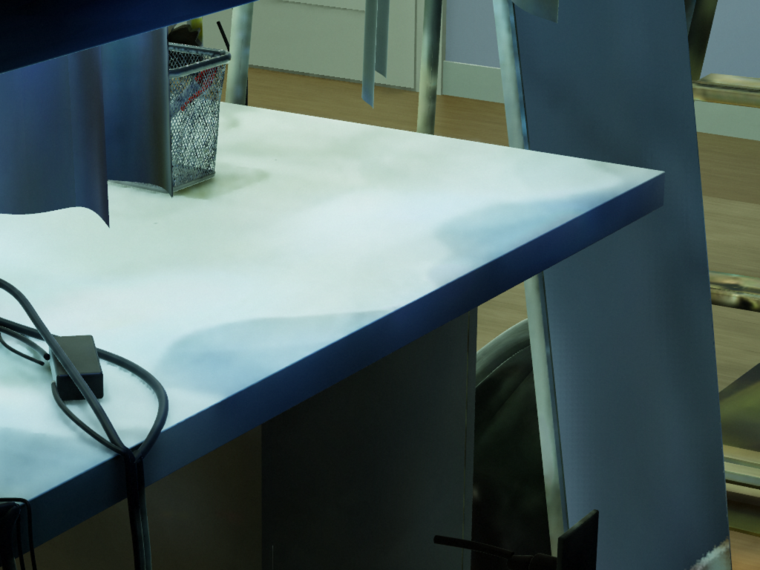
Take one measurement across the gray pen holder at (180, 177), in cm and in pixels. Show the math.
True size ≈ 11.6 cm
Opposite edges: (199, 46), (203, 180)
Apparent size = √((203 - 199)² + (180 - 46)²) = 134 px
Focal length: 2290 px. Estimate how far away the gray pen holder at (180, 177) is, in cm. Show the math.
Distance from the camera = focal length · true size / apparent size = 2290 · 11.6 / 134 = 198.2 cm
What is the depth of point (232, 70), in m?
2.41
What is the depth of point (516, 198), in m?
1.93
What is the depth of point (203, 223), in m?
1.85
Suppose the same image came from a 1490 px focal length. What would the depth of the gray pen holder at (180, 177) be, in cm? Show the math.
Distance from the camera = focal length · true size / apparent size = 1490 · 11.6 / 134 = 129.0 cm
